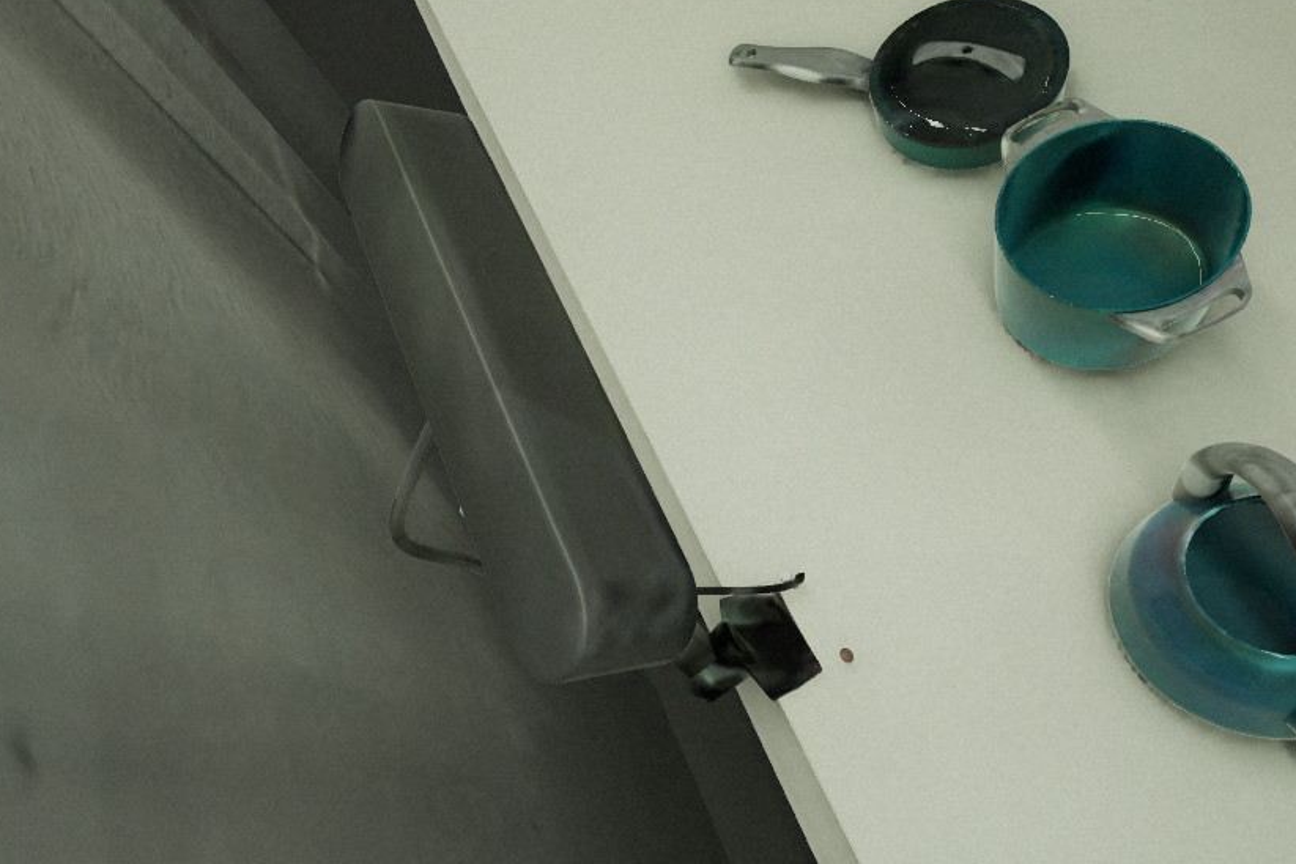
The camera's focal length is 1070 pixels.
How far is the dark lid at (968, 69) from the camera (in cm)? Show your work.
True size ≈ 11.5 cm
Opposite edges: (887, 125), (1048, 15)
Size in pixels = √((1048 - 887)² + (125 - 15)²) = 195 px
Distance from the camera = focal length · true size / size in pixels = 1070 · 11.5 / 195 = 63.1 cm
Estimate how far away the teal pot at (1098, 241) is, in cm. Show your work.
True size ≈ 13.0 cm
Opposite edges: (1122, 120), (1122, 368)
Size in pixels = 368 - 120 = 248 px
Distance from the camera = focal length · true size / size in pixels = 1070 · 13.0 / 248 = 56.1 cm
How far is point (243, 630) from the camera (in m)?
0.465
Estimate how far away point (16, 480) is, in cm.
37.1
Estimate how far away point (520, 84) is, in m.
0.836
